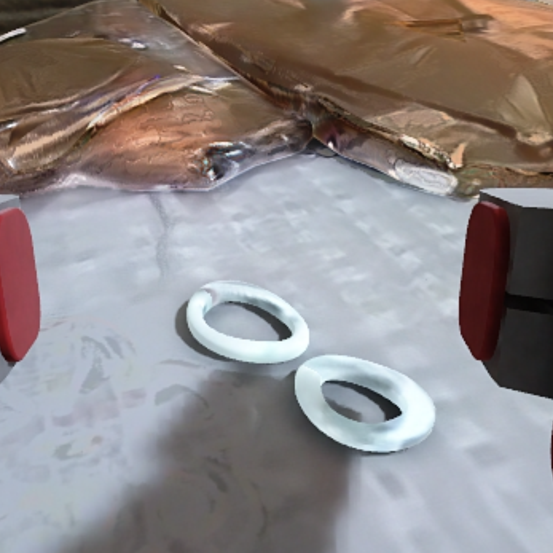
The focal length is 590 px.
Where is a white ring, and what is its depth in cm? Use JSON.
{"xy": [251, 348], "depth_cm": 20.1}
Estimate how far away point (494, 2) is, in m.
0.469
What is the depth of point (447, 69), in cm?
34.6
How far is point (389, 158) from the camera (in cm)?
31.3
